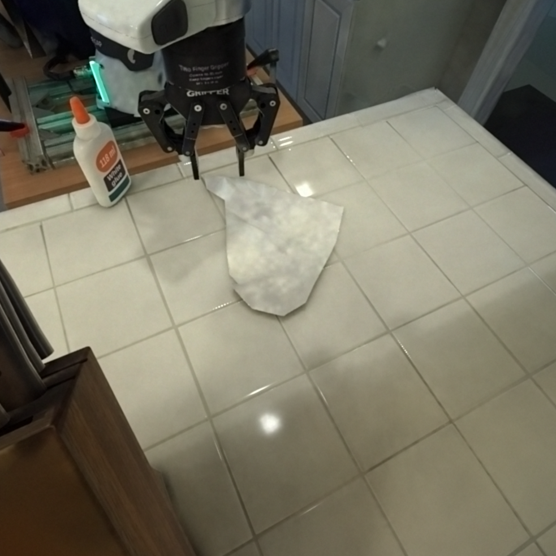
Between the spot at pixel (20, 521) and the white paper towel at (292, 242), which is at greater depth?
the white paper towel at (292, 242)

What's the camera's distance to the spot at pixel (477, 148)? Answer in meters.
0.626 m

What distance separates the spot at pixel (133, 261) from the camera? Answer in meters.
0.485 m

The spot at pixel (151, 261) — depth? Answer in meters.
0.486 m

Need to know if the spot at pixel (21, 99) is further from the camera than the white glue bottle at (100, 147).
yep

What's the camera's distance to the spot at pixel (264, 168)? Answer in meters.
0.582 m

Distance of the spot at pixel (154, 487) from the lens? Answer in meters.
0.278 m

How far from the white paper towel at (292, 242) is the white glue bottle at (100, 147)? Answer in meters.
0.261 m

